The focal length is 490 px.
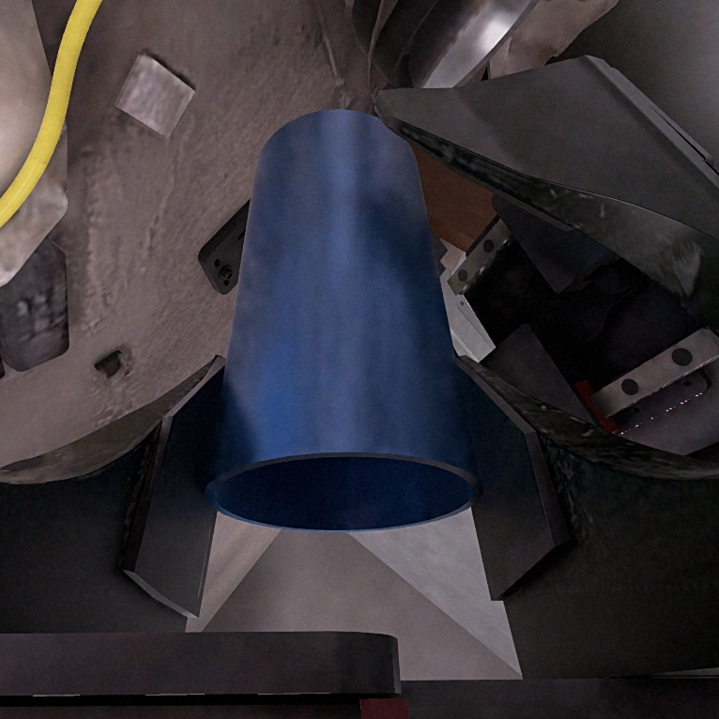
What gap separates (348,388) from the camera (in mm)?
104

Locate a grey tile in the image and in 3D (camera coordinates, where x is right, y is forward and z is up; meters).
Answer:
(160, 99), at (-0.112, 0.257, 0.146)

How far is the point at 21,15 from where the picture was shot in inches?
6.28

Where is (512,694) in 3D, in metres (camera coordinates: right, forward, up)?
(0.021, 0.073, -0.046)

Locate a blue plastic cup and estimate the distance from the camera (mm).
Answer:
(315, 363), 107 mm

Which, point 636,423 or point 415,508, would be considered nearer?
point 415,508

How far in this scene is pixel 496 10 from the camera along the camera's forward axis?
38.3cm

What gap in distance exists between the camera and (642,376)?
17.1 centimetres

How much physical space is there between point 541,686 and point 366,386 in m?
0.056

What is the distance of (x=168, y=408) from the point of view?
0.340 feet

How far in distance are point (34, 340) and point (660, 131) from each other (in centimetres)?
30.9

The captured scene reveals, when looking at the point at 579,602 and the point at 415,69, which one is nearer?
the point at 579,602

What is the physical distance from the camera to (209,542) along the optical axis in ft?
0.415

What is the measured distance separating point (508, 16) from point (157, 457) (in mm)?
449

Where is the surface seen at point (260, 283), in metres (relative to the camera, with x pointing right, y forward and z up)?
(-0.027, 0.128, 0.021)

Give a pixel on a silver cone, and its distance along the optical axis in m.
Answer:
(442, 33), 0.311 m

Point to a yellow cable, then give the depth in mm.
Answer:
[81,26], 169 mm

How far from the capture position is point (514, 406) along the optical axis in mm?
105

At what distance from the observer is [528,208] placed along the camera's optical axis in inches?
5.29

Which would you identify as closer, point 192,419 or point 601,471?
point 601,471

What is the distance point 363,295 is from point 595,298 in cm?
11.2
